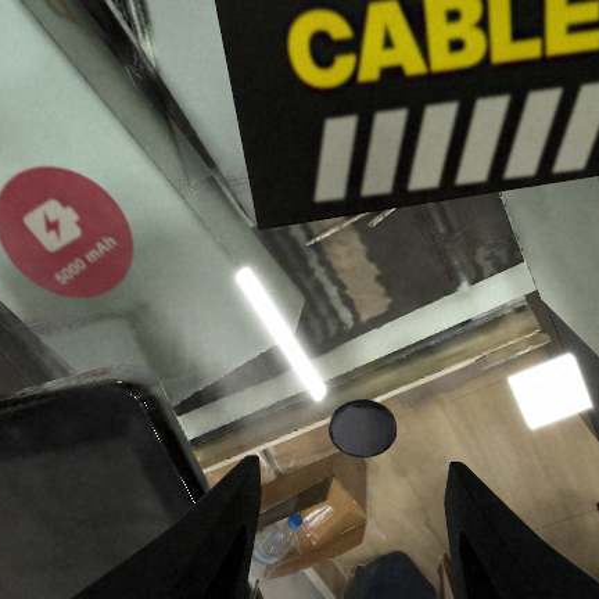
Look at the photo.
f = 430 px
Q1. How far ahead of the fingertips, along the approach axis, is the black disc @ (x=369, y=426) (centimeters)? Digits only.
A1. 2.0

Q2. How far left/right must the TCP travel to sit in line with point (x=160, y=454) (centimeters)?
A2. 5.5 left

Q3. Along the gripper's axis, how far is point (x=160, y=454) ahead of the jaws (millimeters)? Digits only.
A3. 14

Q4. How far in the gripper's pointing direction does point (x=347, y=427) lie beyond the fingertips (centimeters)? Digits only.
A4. 2.0

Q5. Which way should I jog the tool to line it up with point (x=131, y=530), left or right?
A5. left

